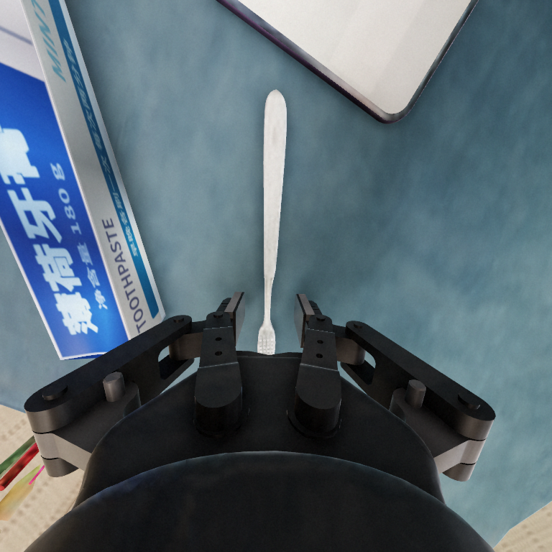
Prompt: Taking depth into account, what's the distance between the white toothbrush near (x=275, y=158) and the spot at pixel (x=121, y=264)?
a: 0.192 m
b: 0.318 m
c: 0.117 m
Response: c

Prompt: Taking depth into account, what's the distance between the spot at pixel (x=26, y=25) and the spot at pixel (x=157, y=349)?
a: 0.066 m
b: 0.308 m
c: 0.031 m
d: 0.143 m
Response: d

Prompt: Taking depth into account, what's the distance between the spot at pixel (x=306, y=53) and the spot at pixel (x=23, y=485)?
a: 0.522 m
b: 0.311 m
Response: b

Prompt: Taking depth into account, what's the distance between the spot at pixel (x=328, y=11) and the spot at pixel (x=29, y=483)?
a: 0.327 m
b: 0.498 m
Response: a

